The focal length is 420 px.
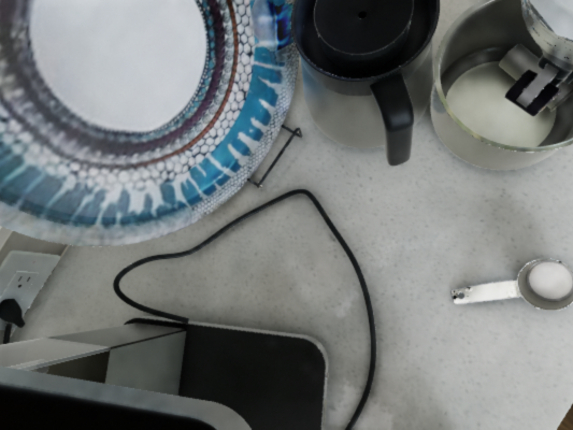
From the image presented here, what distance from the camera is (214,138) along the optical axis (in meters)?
0.51

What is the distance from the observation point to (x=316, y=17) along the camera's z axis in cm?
38.2

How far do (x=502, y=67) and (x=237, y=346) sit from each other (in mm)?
458

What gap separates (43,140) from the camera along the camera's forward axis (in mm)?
396

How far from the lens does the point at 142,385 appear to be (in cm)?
41.6

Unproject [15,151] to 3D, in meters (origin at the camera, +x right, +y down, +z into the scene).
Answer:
(-0.254, -0.060, 0.385)

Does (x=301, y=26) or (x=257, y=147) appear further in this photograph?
(x=257, y=147)

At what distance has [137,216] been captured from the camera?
1.597 feet

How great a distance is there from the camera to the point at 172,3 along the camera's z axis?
0.42 metres

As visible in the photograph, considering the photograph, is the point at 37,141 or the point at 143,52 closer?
the point at 37,141

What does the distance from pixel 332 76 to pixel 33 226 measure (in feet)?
1.06

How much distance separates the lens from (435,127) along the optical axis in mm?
496

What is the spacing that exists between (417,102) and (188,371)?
0.41 metres

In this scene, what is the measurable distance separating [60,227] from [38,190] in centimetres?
4.3

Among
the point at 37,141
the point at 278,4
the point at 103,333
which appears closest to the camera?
the point at 37,141

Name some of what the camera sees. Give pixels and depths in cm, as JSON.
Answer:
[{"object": "silver kettle", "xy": [378, 120], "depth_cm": 44.9}, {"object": "black power cord", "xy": [182, 319], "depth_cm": 49.8}, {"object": "silver measuring cup", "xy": [558, 278], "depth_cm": 45.1}]

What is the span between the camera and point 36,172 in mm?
402

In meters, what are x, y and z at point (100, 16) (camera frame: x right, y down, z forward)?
(-0.175, -0.187, 0.388)
